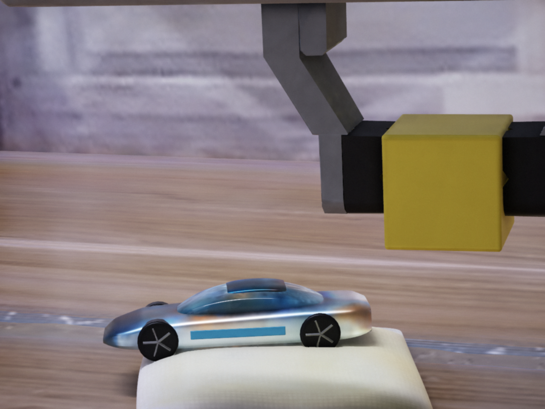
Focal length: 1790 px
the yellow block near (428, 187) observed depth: 372 millimetres
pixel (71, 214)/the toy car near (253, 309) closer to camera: the toy car near (253, 309)
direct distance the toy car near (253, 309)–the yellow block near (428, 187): 144 millimetres
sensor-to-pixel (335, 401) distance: 455 millimetres
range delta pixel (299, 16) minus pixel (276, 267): -276 millimetres
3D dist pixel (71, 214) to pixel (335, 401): 311 millimetres
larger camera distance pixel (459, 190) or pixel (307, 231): pixel (307, 231)
